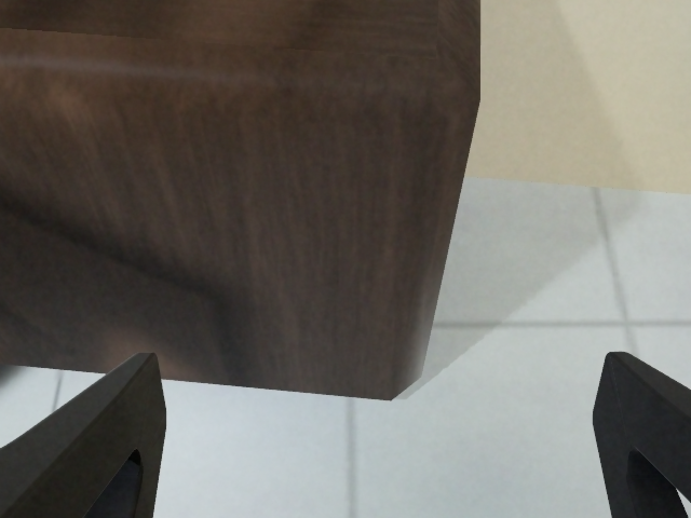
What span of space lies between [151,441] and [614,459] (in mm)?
67

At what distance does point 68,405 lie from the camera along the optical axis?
0.304 feet

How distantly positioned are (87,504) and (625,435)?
0.071m

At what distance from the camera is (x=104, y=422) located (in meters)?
0.091

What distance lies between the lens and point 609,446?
113mm

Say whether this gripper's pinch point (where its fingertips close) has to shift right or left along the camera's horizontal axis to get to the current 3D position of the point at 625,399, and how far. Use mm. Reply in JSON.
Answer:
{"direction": "right", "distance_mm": 34}

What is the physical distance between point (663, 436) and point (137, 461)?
69 mm

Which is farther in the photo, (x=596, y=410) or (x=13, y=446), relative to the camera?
(x=596, y=410)

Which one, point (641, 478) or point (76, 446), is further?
point (641, 478)

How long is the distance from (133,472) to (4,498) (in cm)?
3.7

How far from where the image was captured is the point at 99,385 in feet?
0.325

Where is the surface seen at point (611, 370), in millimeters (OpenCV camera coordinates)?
(39, 16, 113)

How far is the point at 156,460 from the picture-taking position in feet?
0.374

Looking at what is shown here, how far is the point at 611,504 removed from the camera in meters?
0.112

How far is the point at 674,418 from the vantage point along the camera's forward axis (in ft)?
0.301

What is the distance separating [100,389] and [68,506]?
0.020 meters

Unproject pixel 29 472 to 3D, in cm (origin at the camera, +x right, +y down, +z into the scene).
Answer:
(-3.1, 2.1, 7.5)

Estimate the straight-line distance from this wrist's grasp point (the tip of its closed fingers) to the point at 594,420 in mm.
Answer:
34

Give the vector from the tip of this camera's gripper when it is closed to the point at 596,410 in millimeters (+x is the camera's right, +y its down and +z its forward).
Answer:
(34, 4, 1)

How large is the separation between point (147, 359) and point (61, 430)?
2.5 centimetres

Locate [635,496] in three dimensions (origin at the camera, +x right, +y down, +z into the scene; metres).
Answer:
(0.039, 0.032, 0.104)

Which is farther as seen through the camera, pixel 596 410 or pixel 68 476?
pixel 596 410

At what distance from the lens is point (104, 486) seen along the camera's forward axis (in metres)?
0.091

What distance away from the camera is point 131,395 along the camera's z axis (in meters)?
0.101
